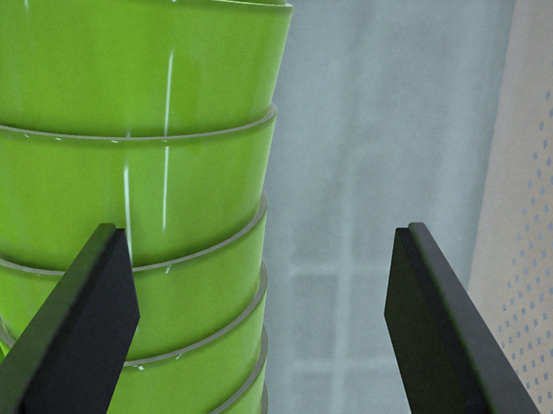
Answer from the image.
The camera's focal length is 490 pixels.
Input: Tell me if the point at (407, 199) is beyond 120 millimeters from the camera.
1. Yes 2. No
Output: 1
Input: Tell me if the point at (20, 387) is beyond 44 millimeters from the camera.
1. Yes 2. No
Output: 1
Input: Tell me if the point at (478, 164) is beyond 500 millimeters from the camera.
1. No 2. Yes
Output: 1
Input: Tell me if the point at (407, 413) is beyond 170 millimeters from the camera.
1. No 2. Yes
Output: 2
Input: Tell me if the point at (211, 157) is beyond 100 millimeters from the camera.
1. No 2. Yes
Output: 2
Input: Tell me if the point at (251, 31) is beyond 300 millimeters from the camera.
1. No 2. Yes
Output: 1
